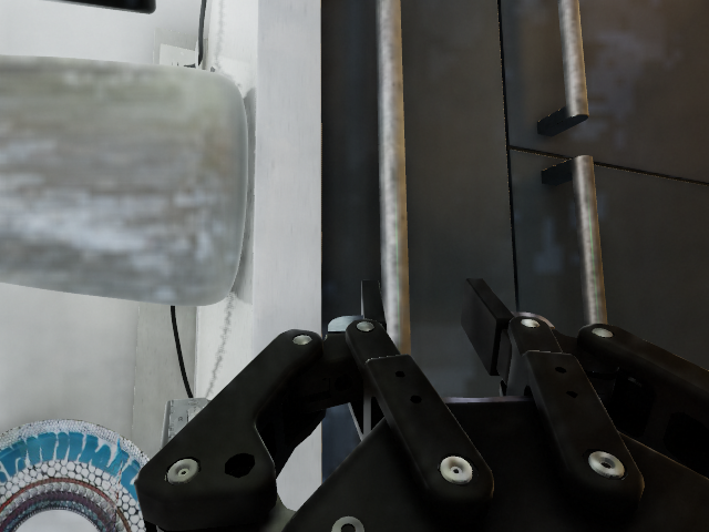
Ranking the point at column 36, row 94 and the point at column 694, row 422 by depth, the farther comes out as the point at column 36, row 94.
Of the point at column 273, row 147 and the point at column 674, row 415, the one farther from the camera is the point at column 273, row 147.
The point at column 577, row 487 lies at roughly 68 millimeters from the camera.
